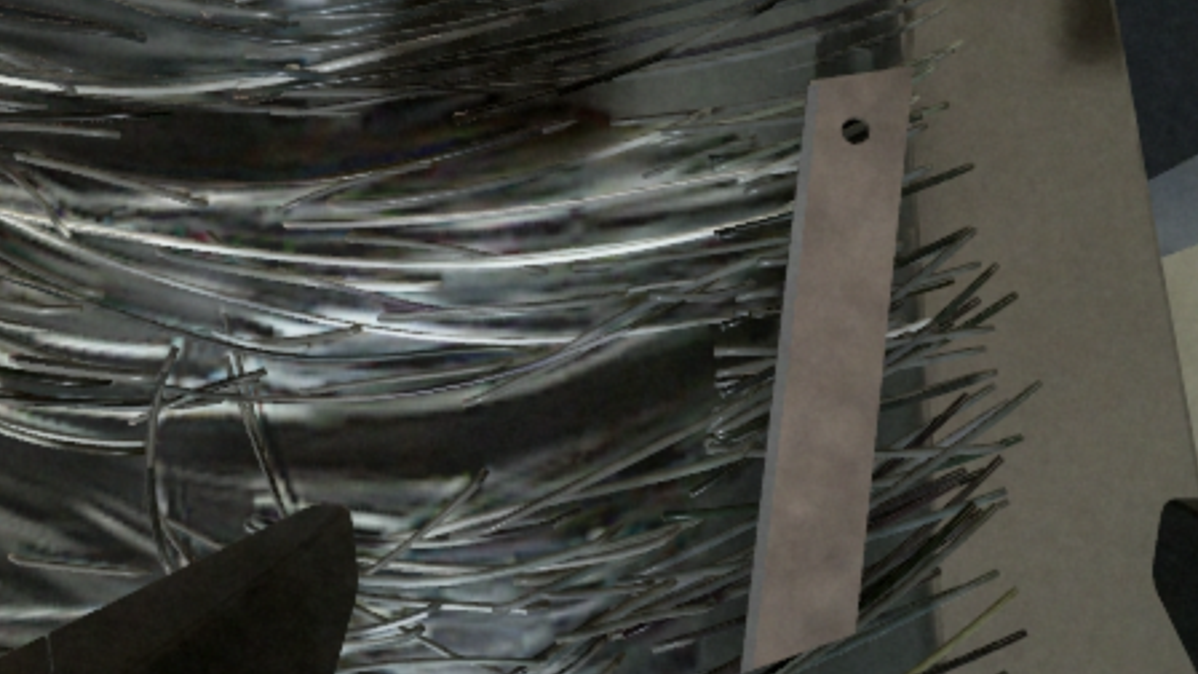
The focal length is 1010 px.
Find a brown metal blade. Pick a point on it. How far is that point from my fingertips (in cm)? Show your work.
Where the fingertips would meet: pixel (752, 549), depth ~ 10.9 cm
Brown metal blade: pixel (857, 217), depth ~ 17.7 cm
Ahead = object depth - fingertip depth = 17.7 - 10.9 = 6.8 cm
Right of the fingertips ~ 2.6 cm
Down from the fingertips ~ -4.2 cm
Total distance = sqrt(ahead**2 + right**2 + down**2) = sqrt(6.8**2 + 2.6**2 + (-4.2)**2) = 8.4 cm
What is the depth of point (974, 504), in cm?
18.7
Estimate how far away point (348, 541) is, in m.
0.11
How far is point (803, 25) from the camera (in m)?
0.20
